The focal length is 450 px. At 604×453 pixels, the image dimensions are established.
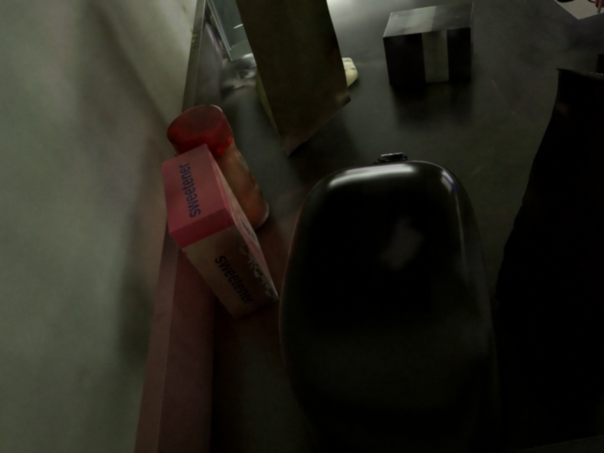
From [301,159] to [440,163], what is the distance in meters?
0.211

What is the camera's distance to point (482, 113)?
2.172ft

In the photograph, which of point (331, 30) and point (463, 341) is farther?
point (331, 30)

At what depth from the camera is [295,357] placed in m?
0.315

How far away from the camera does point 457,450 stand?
0.334 meters

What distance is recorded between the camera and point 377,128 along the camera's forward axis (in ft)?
2.316

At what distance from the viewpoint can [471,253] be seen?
0.316m

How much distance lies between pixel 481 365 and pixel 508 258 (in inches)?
5.02

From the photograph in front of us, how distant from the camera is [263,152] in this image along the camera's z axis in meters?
0.747

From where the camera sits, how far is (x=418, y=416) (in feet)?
0.981

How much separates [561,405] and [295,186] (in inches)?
16.69

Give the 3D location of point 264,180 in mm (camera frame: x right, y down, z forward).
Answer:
(-58, -72, 700)

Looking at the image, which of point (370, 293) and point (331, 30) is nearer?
point (370, 293)

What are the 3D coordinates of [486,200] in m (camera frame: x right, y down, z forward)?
(0.228, -0.032, 0.558)

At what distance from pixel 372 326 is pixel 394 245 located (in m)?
0.062

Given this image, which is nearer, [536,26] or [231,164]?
[231,164]

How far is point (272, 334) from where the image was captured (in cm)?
51.7
